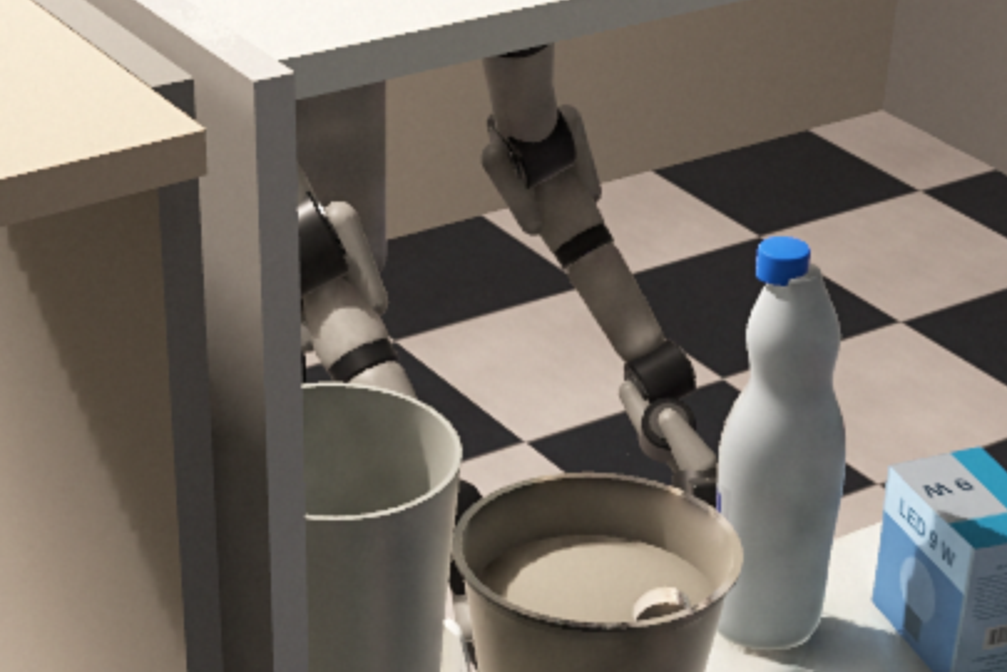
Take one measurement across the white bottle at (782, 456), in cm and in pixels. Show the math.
Physical span: about 7.7 cm
Edge pixels: (718, 453), (844, 460)
Apparent span = sqrt((844 - 718)^2 + (460 - 453)^2) = 126 px
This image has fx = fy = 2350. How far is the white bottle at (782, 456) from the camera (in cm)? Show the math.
Depth = focal length * physical span / apparent span = 2350 * 7.7 / 126 = 143.6 cm
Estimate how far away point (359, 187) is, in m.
2.343
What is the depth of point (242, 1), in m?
0.862
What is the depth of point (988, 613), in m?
1.453
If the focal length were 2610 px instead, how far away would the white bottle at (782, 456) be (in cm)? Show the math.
Depth = focal length * physical span / apparent span = 2610 * 7.7 / 126 = 159.5 cm
